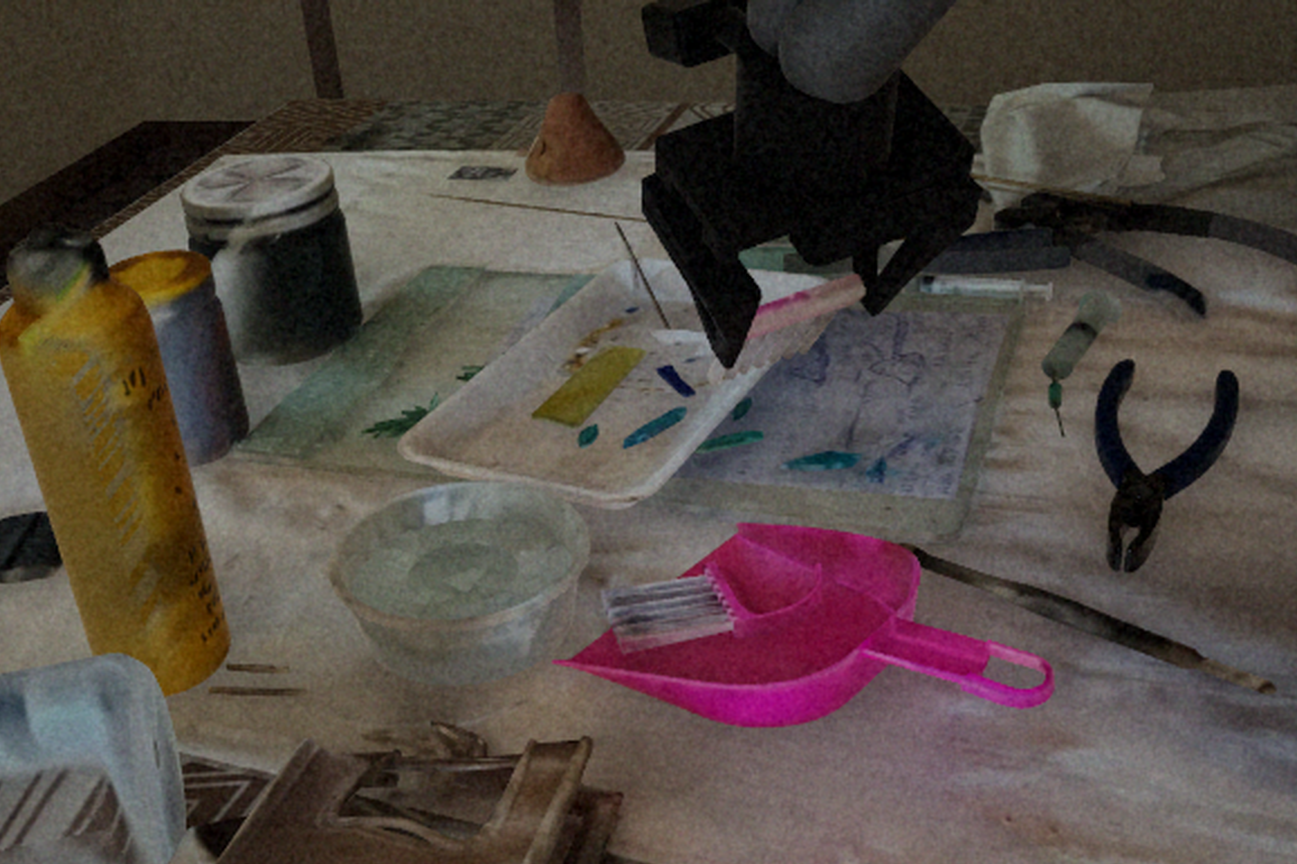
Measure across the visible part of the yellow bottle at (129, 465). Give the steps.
Physical size ≈ 6.2 cm
Edges: (40, 489), (185, 451)
Size in pixels = √((185 - 40)² + (489 - 451)²) = 150 px
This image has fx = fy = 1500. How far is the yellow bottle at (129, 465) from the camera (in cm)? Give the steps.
Depth = focal length × physical size / size in pixels = 1500 × 6.2 / 150 = 62.0 cm
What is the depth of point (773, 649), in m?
0.640
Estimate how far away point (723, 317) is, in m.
0.566
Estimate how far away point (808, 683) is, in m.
0.581
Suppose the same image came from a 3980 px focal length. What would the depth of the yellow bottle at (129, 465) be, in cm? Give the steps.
Depth = focal length × physical size / size in pixels = 3980 × 6.2 / 150 = 164.5 cm
